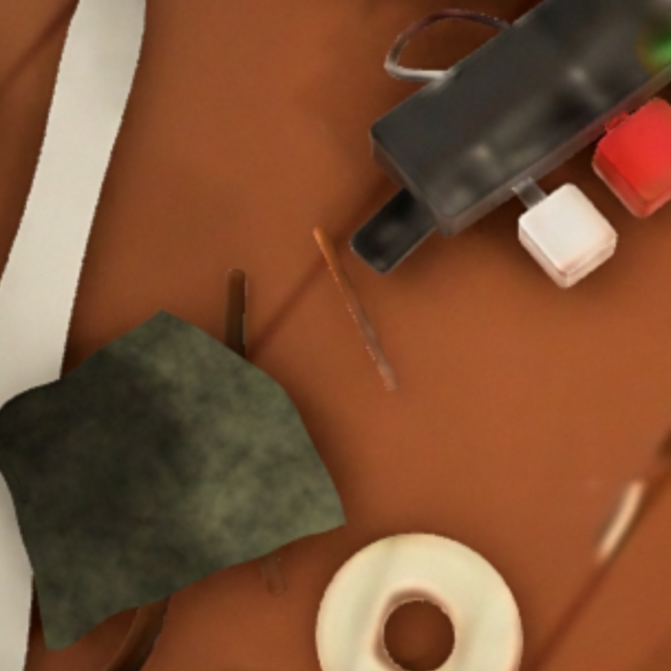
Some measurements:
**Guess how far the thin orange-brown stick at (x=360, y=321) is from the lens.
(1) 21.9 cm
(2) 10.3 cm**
(1) 21.9 cm

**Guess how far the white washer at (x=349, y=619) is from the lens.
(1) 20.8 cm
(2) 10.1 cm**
(1) 20.8 cm

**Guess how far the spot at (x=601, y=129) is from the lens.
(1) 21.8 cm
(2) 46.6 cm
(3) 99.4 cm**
(1) 21.8 cm

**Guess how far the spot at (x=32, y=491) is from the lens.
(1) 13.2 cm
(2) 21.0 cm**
(2) 21.0 cm

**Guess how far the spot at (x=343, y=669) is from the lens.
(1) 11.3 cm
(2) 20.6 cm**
(2) 20.6 cm

